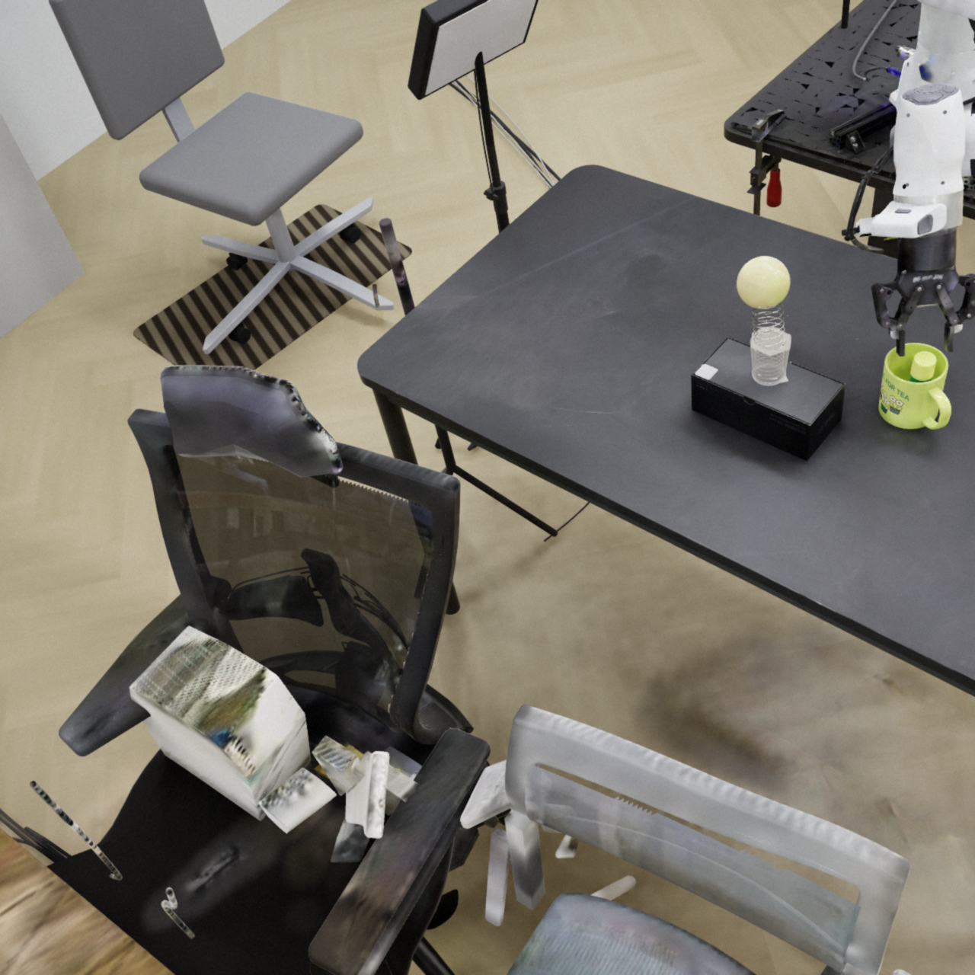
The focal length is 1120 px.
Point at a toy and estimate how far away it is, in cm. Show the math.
Pixel: (770, 279)
Edges: (762, 256), (764, 385)
Span in pixels = sqrt((764 - 762)**2 + (385 - 256)**2) = 129 px
Real span ~ 19.4 cm
Depth = focal length * real span / span in pixels = 1120 * 19.4 / 129 = 168.4 cm
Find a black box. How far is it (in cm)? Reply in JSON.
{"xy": [803, 405], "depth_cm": 161.2}
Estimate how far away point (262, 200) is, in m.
2.78
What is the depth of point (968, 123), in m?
1.49
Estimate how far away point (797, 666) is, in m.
2.25
